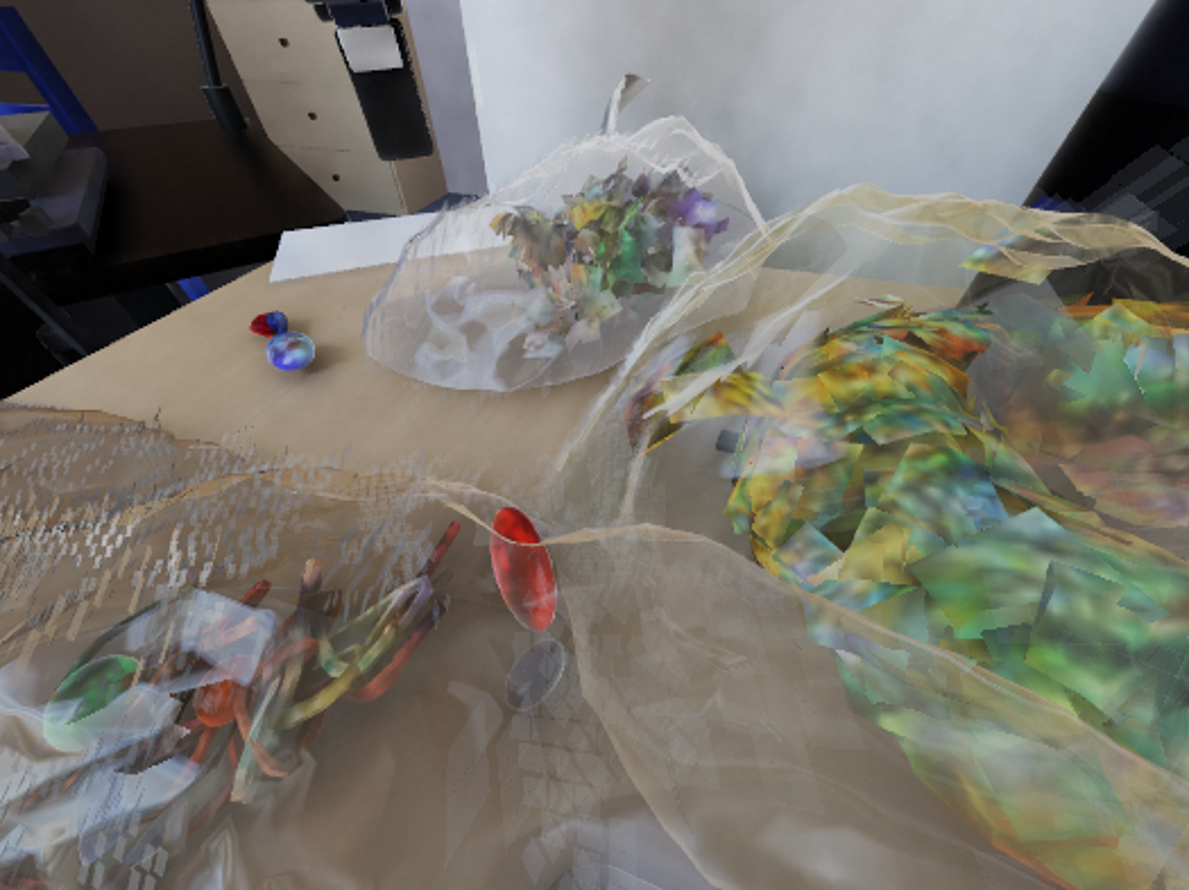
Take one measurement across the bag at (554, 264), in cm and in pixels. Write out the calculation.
Real span ≈ 18.2 cm
Opposite edges: (398, 374), (731, 142)
Span in the image = √((731 − 398)² + (374 − 142)²) = 406 px
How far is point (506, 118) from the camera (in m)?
0.345
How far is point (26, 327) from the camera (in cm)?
36.3
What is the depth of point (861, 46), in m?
0.264
